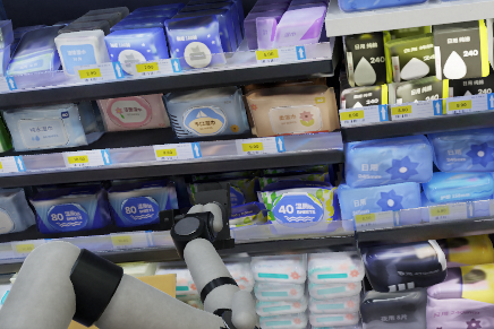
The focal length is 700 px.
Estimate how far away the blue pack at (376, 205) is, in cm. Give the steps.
Actual span ≈ 17.3 cm
Edges: (340, 204), (419, 208)
Span in pixels = sqrt((419 - 340)^2 + (208 - 204)^2) = 79 px
Depth = focal length * actual span / span in pixels = 700 * 17.3 / 79 = 153.3 cm
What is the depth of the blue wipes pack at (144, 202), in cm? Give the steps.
Actual span ≈ 16.8 cm
Edges: (108, 208), (176, 198)
Span in pixels = sqrt((176 - 108)^2 + (208 - 198)^2) = 69 px
Depth = focal length * actual span / span in pixels = 700 * 16.8 / 69 = 170.4 cm
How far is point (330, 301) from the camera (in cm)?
159.5
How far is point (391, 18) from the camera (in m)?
1.330
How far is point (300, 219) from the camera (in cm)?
154.9
